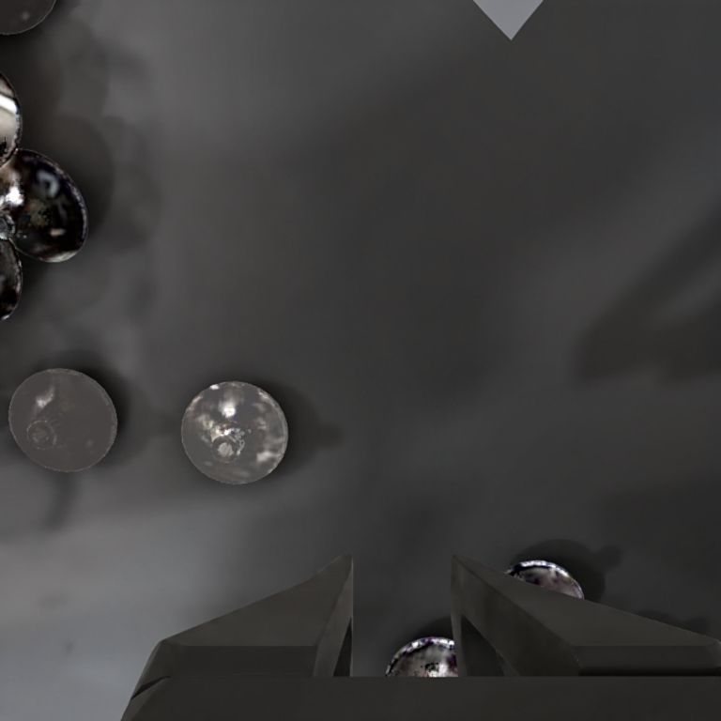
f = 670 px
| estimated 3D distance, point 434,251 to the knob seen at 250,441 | 73 mm. |
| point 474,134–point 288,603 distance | 133 mm. |
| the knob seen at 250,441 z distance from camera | 186 mm. |
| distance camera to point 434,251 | 186 mm. |
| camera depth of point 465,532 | 204 mm. |
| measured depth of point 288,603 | 98 mm. |
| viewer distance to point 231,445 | 178 mm. |
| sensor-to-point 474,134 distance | 180 mm. |
